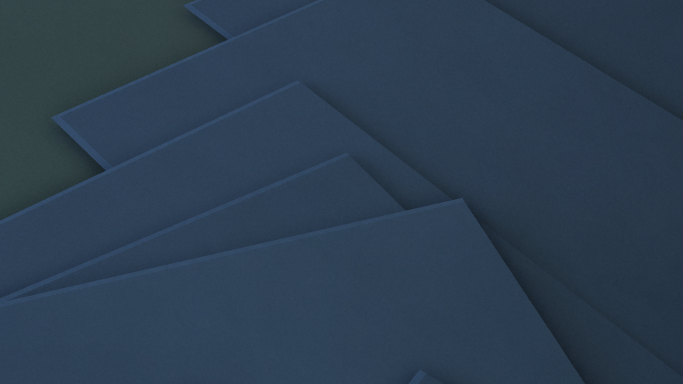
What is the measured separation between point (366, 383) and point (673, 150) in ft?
0.615

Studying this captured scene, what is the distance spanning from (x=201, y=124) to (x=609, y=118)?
7.01 inches

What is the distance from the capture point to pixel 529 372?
34.2 centimetres

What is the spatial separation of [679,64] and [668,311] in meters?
0.162

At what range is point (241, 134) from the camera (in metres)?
0.423

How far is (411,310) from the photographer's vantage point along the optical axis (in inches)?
14.04

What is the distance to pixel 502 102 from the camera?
0.454 metres

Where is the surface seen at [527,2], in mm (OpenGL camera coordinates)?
(94, 96, -519)

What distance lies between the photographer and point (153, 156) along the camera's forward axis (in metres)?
0.409

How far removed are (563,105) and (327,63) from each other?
10.8 cm

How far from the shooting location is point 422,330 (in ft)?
1.150

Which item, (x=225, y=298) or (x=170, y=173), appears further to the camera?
(x=170, y=173)

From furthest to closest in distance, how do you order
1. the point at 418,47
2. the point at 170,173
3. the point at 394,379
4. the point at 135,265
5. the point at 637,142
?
the point at 418,47, the point at 637,142, the point at 170,173, the point at 135,265, the point at 394,379

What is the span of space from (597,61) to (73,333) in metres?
0.279

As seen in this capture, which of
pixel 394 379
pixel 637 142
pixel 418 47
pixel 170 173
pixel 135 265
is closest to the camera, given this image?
pixel 394 379

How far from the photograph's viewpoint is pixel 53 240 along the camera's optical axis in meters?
0.373

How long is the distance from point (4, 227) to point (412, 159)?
16.2cm

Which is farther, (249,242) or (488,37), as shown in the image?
(488,37)

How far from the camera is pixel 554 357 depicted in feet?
1.139

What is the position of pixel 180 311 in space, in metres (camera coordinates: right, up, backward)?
(-0.055, -0.041, -0.347)

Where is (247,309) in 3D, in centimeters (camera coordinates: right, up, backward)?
(-3.2, -4.0, -35.1)

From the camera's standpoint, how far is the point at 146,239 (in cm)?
37.3
